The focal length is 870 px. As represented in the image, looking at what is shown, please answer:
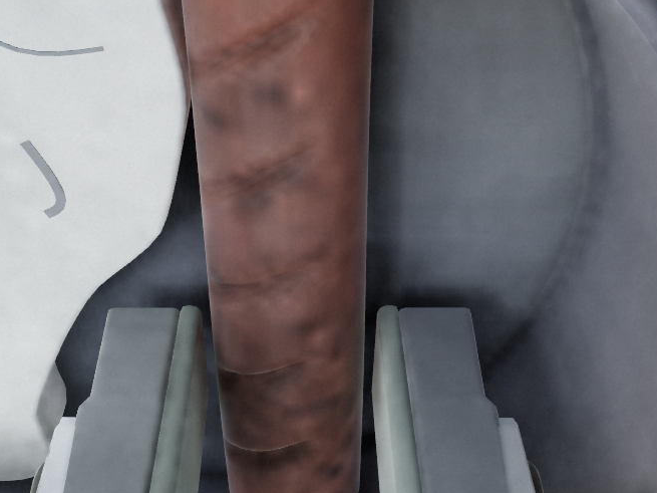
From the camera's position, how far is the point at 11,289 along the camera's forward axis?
104 mm

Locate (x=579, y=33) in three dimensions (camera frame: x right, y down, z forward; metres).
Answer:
(0.029, -0.024, 0.100)

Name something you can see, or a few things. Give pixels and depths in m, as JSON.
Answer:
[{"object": "brown sausage", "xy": [254, 179], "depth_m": 0.090}]

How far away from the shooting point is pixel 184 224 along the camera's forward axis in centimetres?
11.4

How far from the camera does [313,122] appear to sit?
0.09 m

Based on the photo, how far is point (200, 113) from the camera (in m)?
0.09

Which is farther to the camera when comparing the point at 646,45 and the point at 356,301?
the point at 356,301

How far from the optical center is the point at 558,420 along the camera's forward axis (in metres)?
0.11

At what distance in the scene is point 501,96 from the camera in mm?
104

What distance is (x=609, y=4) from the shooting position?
0.08 m

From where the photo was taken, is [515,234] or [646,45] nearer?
[646,45]

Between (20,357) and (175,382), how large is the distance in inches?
0.95

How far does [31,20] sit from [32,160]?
0.02 meters

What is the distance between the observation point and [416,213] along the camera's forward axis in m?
0.11

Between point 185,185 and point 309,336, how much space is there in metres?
0.03

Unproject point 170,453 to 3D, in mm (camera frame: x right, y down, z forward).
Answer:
(-17, 22, 93)

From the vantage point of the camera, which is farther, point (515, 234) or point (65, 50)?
point (515, 234)

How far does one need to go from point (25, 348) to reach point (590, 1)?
0.08 metres
